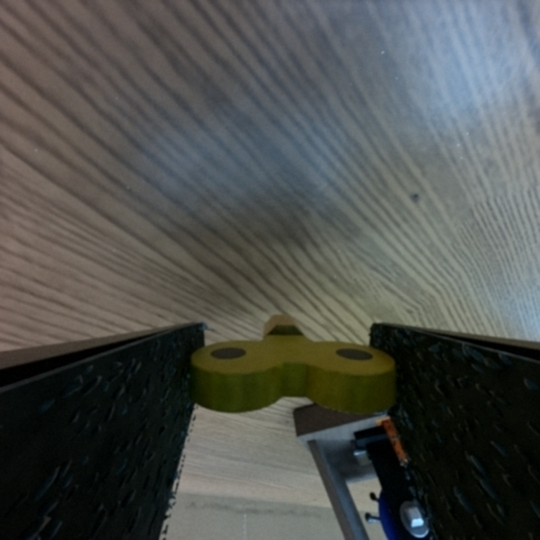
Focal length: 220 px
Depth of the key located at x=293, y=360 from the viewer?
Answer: ~0.051m.
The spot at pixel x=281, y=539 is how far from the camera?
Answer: ~0.411m.
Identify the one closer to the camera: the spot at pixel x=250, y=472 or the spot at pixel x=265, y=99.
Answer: The spot at pixel x=265, y=99.
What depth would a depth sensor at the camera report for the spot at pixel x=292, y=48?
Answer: ~0.074m.
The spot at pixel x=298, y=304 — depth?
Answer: ~0.142m.
